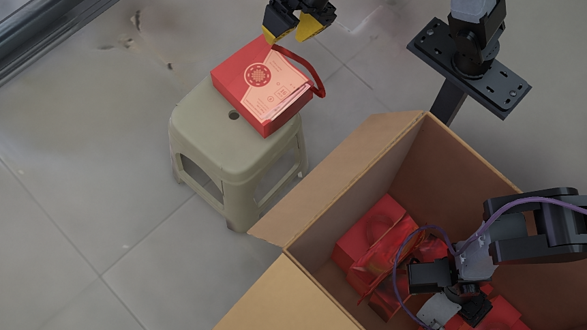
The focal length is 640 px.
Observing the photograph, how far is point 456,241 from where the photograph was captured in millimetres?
1315

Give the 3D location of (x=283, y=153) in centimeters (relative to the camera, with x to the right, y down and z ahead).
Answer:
(-2.1, -2.5, 132.9)

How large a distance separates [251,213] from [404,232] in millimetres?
336

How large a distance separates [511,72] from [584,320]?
0.45m

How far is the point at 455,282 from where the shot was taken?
108.6 cm

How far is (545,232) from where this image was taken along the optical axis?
876 mm

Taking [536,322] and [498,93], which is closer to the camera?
[498,93]

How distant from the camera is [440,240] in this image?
1.36m

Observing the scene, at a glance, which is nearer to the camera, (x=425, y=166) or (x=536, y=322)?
(x=425, y=166)

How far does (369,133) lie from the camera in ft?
3.69

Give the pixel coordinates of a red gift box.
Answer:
(279, 82)

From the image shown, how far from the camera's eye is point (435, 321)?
48.13 inches

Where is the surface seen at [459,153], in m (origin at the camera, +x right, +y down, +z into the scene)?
(0.273, -0.019, 1.062)

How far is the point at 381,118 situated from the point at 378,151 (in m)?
0.13

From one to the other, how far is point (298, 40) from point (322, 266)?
0.53 m

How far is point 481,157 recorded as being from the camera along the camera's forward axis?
3.371 feet

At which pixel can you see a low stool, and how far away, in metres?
[191,119], 1.285 metres

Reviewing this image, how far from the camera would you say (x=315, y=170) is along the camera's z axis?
45.27 inches

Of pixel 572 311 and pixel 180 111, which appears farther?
pixel 180 111
